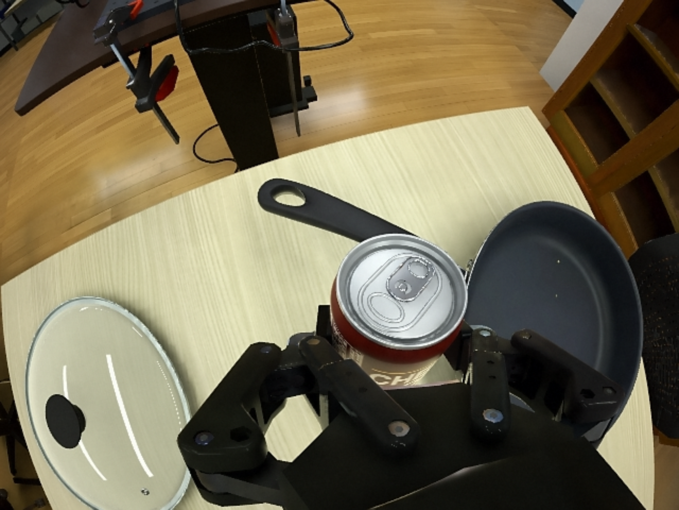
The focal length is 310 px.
**The point at (139, 116) is how far from the glass lid at (102, 352)?
[A] 682 mm
[B] 146 mm
[C] 316 mm
[D] 1471 mm**
D

**distance from the point at (247, 270) to the point at (50, 286)?
[A] 583 mm
[B] 415 mm
[C] 296 mm
[D] 819 mm**
C

**Estimate the camera's range to the point at (209, 422).
[A] 69 mm
[B] 136 mm**
A

**please estimate depth for the point at (247, 270)
[A] 538 mm
[B] 941 mm
[C] 307 mm
[D] 1646 mm**
C

**Quick check: how far is the point at (380, 260) from the point at (232, 136)?
[A] 295 mm
[B] 1032 mm
[C] 158 mm
[D] 552 mm**
D

**How distant is the point at (209, 422) from the point at (433, 340)?
[A] 77 mm
[B] 37 mm**
A

**Tell me the distance between the camera and the glass lid at (102, 352).
[A] 137 mm
[B] 244 mm**
B

**The point at (232, 136) closer than the point at (433, 340)?
[A] Yes
[B] No**
B

